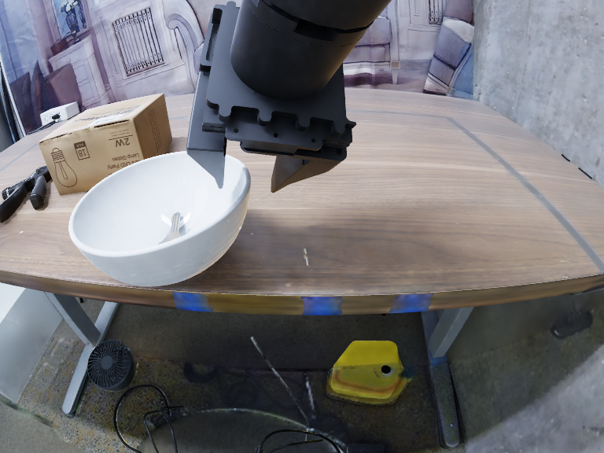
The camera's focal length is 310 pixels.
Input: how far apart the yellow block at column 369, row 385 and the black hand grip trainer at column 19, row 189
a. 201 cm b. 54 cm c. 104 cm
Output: c.
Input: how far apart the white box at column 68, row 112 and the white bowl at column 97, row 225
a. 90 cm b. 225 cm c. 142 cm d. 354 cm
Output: a.
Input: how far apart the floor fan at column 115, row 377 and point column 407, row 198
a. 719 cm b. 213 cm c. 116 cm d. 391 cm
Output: c.
